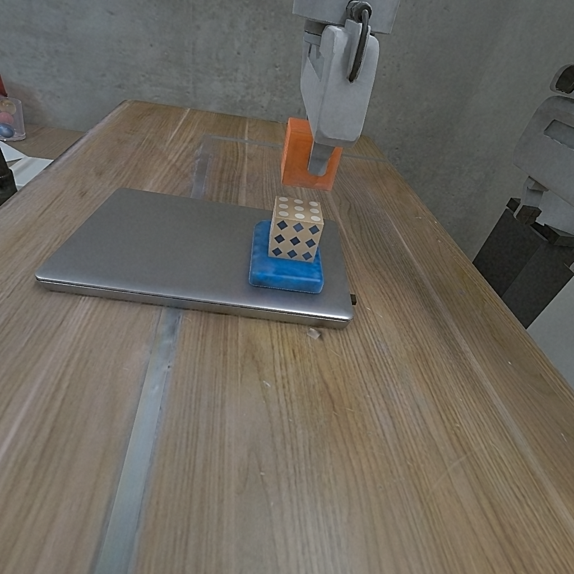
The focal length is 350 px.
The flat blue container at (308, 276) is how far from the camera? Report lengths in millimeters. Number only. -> 408
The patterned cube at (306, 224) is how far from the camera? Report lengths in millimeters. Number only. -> 397
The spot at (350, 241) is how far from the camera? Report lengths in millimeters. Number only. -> 580
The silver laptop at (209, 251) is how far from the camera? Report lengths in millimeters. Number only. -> 451
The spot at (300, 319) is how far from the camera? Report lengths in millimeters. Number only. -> 401
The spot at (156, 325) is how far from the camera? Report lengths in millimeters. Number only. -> 373
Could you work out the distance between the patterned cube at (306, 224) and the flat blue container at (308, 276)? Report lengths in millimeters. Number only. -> 61
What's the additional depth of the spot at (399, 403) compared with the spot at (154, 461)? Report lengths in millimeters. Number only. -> 78
